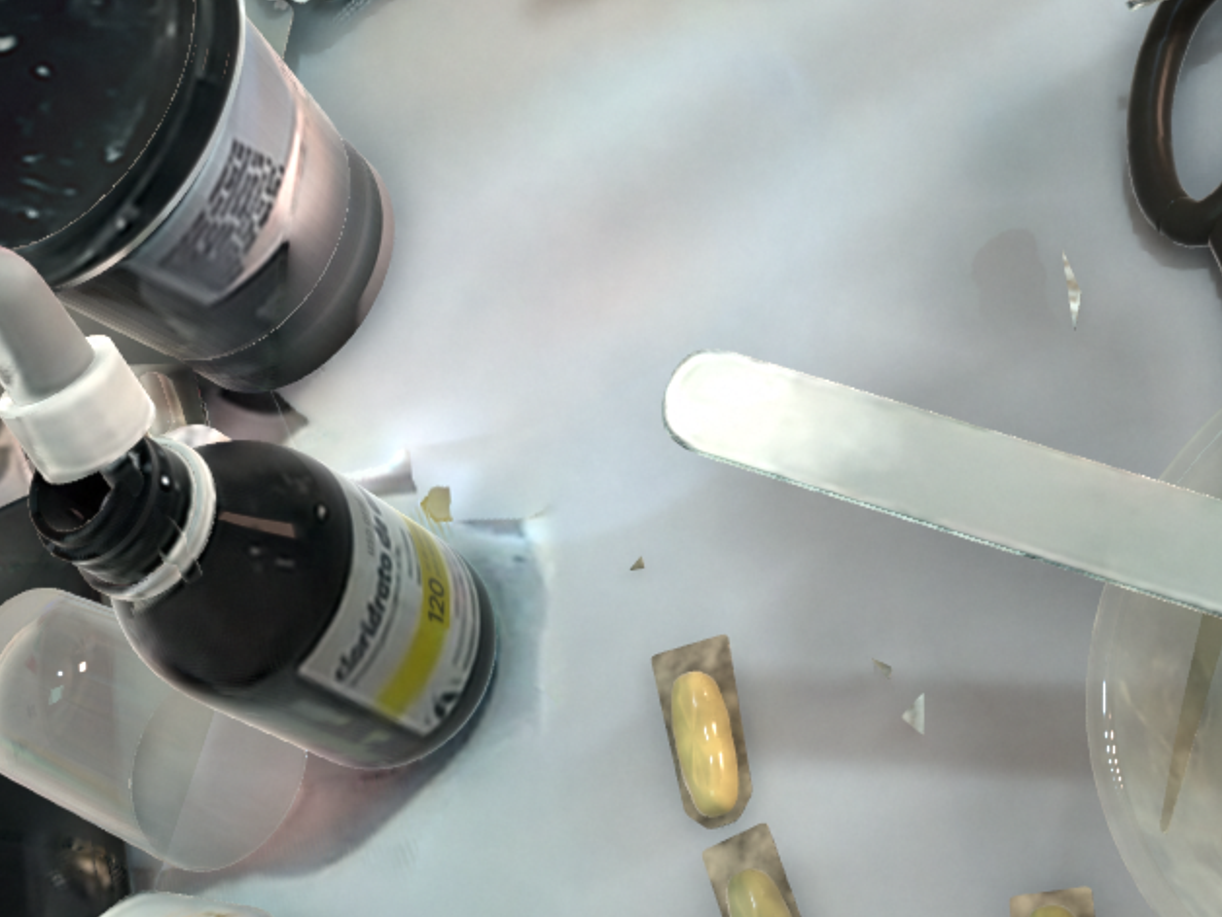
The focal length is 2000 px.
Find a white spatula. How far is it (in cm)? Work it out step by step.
Pixel: (1160, 534)
Edge pixels: (1068, 570), (1101, 463)
Size in pixels = sqrt((1101 - 1068)^2 + (570 - 463)^2) = 112 px
Real size: about 1.7 cm
Depth = focal length * real size / size in pixels = 2000 * 1.7 / 112 = 30.4 cm
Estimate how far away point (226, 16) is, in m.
0.392
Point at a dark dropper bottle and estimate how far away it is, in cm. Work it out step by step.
Pixel: (333, 610)
Edge pixels: (199, 702), (319, 461)
Size in pixels = sqrt((319 - 199)^2 + (702 - 461)^2) = 269 px
Real size: about 5.0 cm
Depth = focal length * real size / size in pixels = 2000 * 5.0 / 269 = 37.2 cm
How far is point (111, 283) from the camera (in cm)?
41.0
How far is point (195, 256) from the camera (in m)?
0.411
